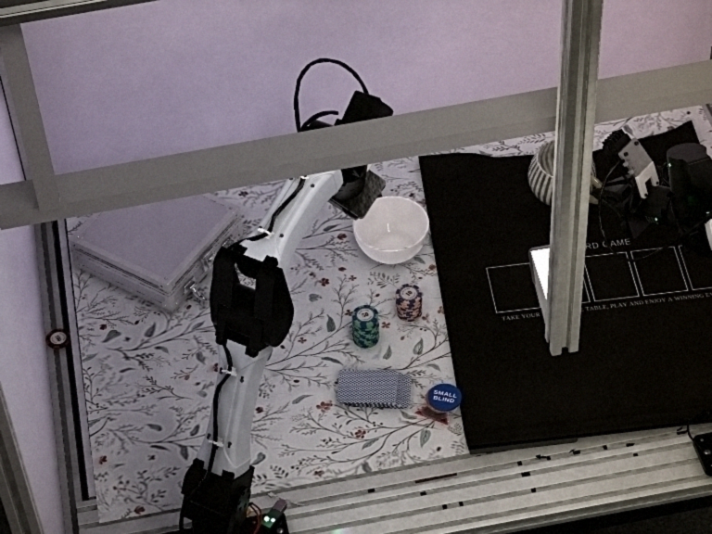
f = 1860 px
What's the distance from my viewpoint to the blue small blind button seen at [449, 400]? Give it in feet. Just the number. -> 9.0
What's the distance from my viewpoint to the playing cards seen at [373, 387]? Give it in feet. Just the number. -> 9.2
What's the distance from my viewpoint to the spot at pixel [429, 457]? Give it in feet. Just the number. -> 8.9
